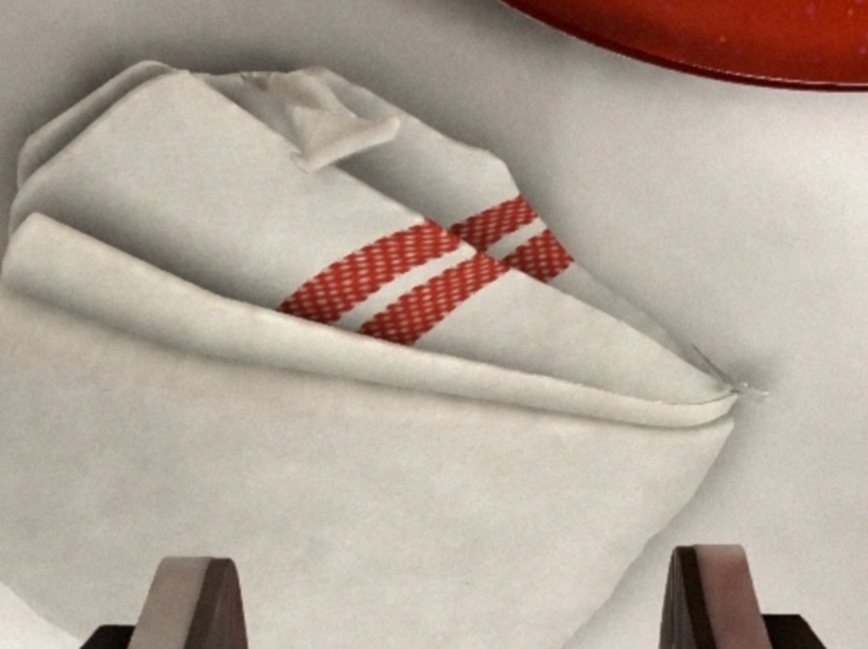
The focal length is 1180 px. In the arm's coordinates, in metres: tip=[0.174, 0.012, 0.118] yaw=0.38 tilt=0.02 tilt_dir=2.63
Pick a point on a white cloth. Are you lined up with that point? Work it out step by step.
White cloth: at (233, 332)
Going straight down, the gripper lands at: (473, 159)
Gap right in the image ~ -0.046 m
Gap up in the image ~ -0.029 m
Image right, in the arm's axes = (cos(yaw), sin(yaw)) = (cos(0.38), sin(0.38)) = (0.929, 0.371)
Image up, in the arm's axes = (-sin(yaw), cos(yaw)) = (-0.371, 0.929)
Move = gap right * image right + gap up * image up = -0.046 * (0.929, 0.371) + (-0.029) * (-0.371, 0.929) = (-0.032, -0.044) m
Goal = tip + move = (0.174, 0.012) + (-0.032, -0.044) = (0.142, -0.032) m
Length of the move = sqrt((-0.032)**2 + (-0.044)**2) = 0.054 m
Lined up (within 0.02 m)? 0.054 >= 0.02, so no
